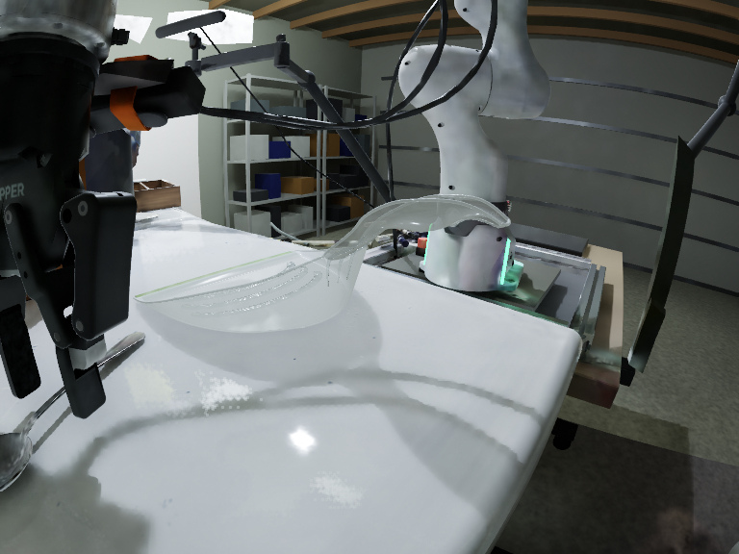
<question>How much distance separates the camera from the clear dust pan near 329,279?</question>
<answer>10.0 inches</answer>
<question>Let me check the distance from the clear dust pan near 329,279 to the metal spoon near 11,470.</question>
<answer>9.1 inches</answer>
<question>Would you say the spot at pixel 174,445 sits under 14 inches away from the camera? Answer yes or no.</question>
<answer>yes</answer>
<question>Please report the distance between the lens and the metal spoon near 11,470.</question>
<answer>3.9 inches</answer>
<question>For the log: distance between the spot at pixel 265,366 and the spot at pixel 387,460?</question>
<answer>4.0 inches</answer>
<question>Which one is deeper in the image, the spot at pixel 146,502 or the spot at pixel 303,339?</question>
<answer>the spot at pixel 303,339</answer>
